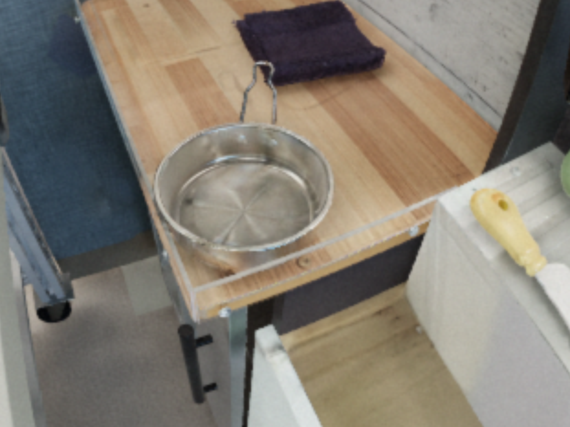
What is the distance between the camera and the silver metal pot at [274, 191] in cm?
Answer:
around 29.8 cm
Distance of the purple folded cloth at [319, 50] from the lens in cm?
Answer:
around 38.6 cm
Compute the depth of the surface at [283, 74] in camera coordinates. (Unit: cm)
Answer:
around 35.9 cm
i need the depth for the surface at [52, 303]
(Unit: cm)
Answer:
around 70.2 cm
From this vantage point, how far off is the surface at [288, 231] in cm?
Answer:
around 28.0 cm
